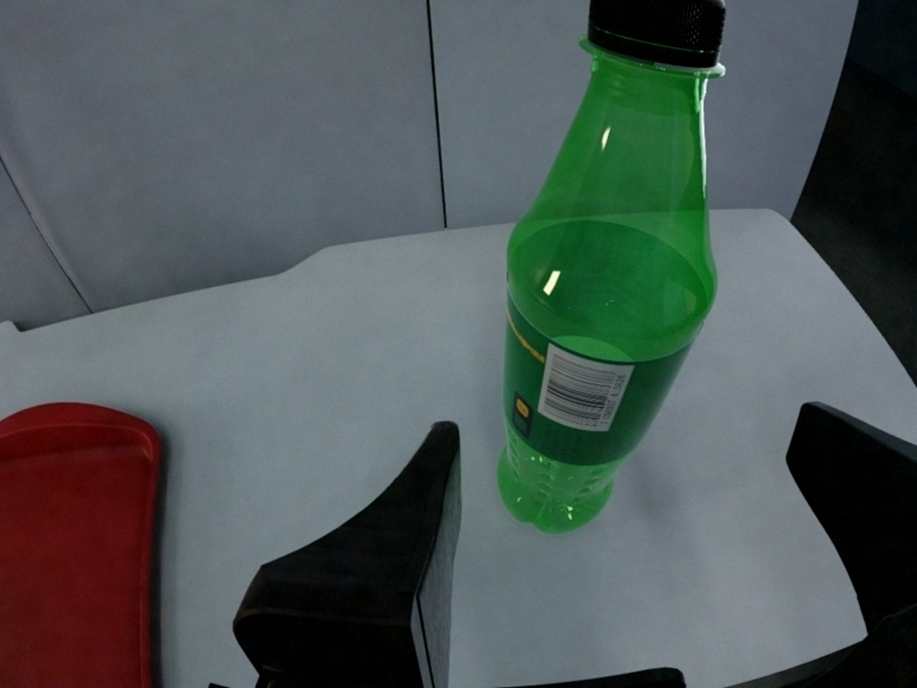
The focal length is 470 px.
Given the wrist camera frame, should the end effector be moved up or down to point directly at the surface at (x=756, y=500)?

down

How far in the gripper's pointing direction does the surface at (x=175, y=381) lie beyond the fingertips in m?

0.175

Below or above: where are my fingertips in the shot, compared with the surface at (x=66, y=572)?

above

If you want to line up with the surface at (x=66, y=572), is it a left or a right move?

left

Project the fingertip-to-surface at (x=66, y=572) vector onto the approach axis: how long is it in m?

0.028

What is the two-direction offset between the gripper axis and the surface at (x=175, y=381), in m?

left: 0.273, then down: 0.079

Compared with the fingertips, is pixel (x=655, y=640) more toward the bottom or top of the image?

bottom

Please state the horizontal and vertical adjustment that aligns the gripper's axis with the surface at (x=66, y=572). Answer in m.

left: 0.310, then down: 0.152

